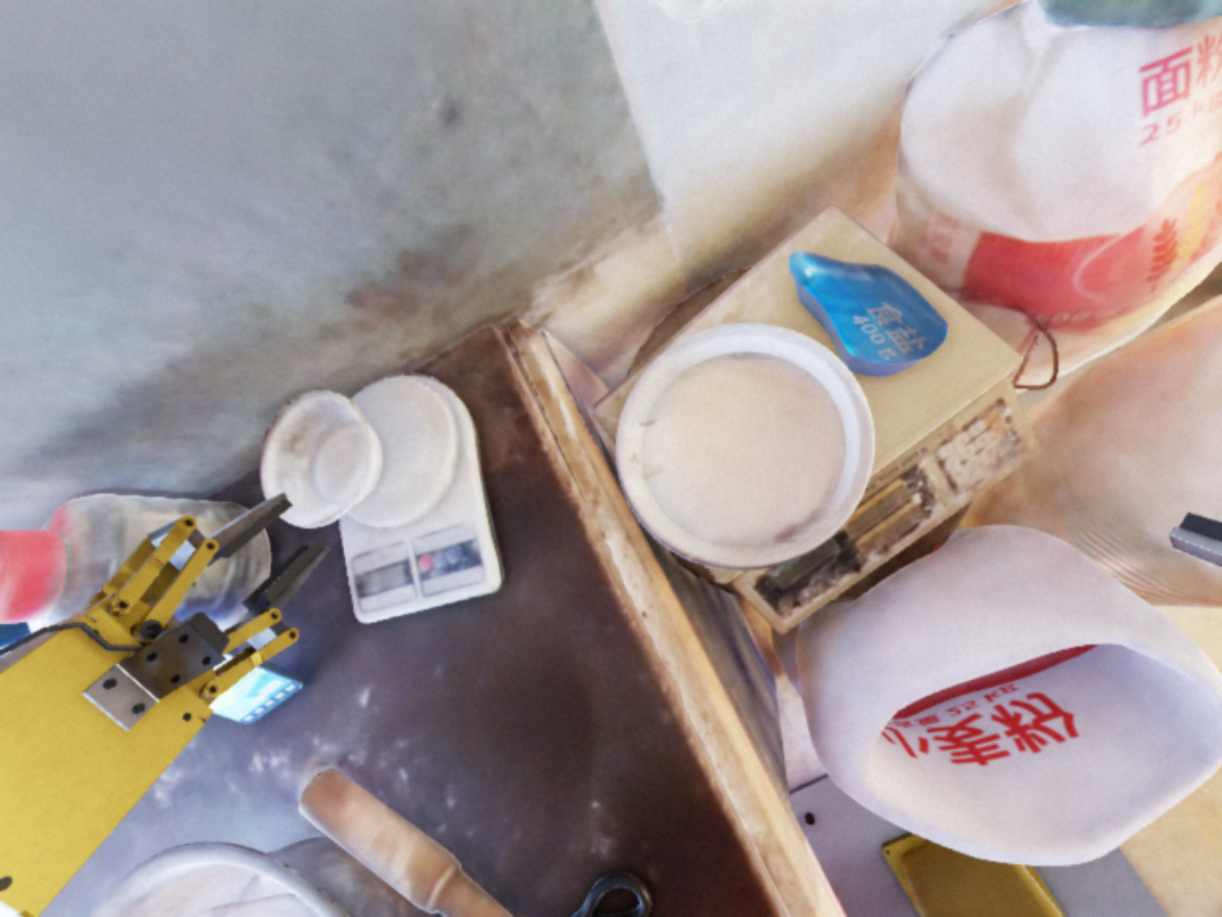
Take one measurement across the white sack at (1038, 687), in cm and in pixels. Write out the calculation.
Real size ≈ 30.0 cm
Edges: (844, 791), (1168, 619)
Size in pixels = sqrt((1168 - 844)^2 + (791 - 619)^2) = 367 px
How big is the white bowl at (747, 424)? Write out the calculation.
Real size ≈ 20.3 cm
Edges: (654, 537), (836, 356)
Size in pixels = sqrt((836 - 654)^2 + (537 - 356)^2) = 257 px
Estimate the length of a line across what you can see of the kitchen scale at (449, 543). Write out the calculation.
Real size ≈ 21.8 cm
Edges: (388, 375), (432, 607)
Size in pixels = sqrt((432 - 388)^2 + (607 - 375)^2) = 236 px
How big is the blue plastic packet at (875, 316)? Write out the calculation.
Real size ≈ 11.0 cm
Edges: (835, 259), (911, 366)
Size in pixels = sqrt((911 - 835)^2 + (366 - 259)^2) = 131 px
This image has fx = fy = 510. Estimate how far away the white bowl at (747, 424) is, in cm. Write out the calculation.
Distance = focal length * real size / size in pixels = 510 * 20.3 / 257 = 40.3 cm
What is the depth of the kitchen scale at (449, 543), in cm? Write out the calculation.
Distance = focal length * real size / size in pixels = 510 * 21.8 / 236 = 47.1 cm
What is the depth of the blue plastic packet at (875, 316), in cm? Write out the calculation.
Distance = focal length * real size / size in pixels = 510 * 11.0 / 131 = 42.8 cm
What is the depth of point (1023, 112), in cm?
41.8
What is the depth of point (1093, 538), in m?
0.526
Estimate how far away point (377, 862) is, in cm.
42.0
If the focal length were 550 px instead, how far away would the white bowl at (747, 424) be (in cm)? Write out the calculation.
Distance = focal length * real size / size in pixels = 550 * 20.3 / 257 = 43.4 cm
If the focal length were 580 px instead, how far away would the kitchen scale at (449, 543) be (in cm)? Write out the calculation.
Distance = focal length * real size / size in pixels = 580 * 21.8 / 236 = 53.6 cm
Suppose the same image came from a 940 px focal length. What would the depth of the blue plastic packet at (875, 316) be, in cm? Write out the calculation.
Distance = focal length * real size / size in pixels = 940 * 11.0 / 131 = 78.9 cm
